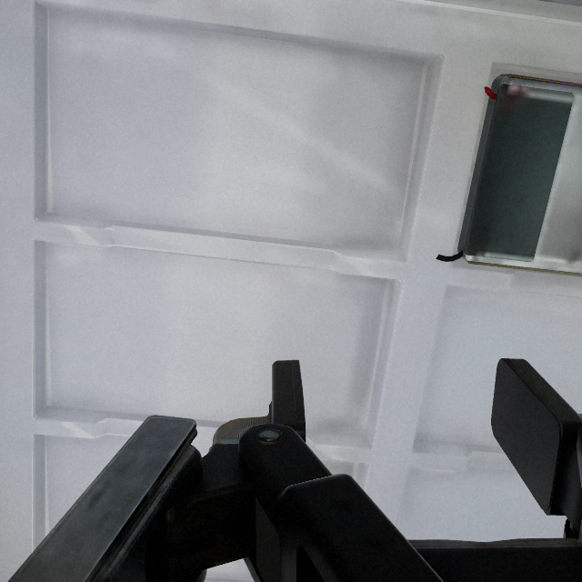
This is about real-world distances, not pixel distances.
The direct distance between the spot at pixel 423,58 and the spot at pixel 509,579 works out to 7 inches.
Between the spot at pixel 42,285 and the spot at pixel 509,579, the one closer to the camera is the spot at pixel 509,579.
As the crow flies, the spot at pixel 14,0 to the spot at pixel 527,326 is 8 inches.
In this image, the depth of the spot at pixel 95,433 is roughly 10 inches.
